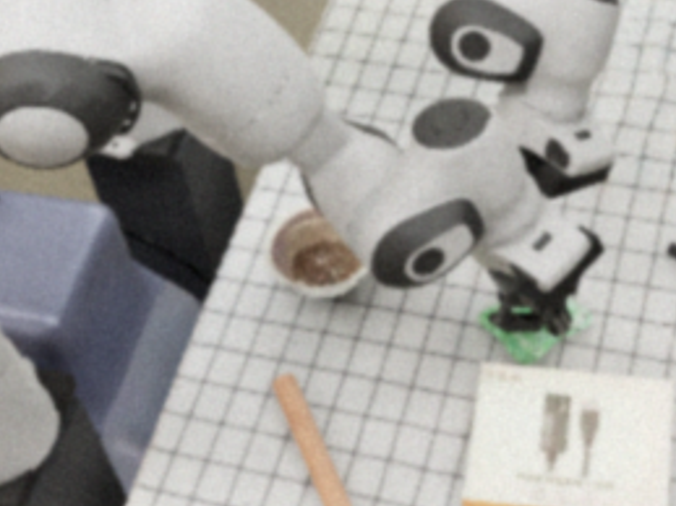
The camera's distance to the point at 194,340 comes out to 5.3 feet.
In this image, the depth of the point at 121,56 is roughly 3.4 feet.
The depth of the bowl @ 277,233 is 5.4 feet.
Seen from the camera, the point at 520,462 lies at a depth of 4.7 feet.
The range offset of the point at 129,363 beyond the point at 447,225 is 1.8 feet.
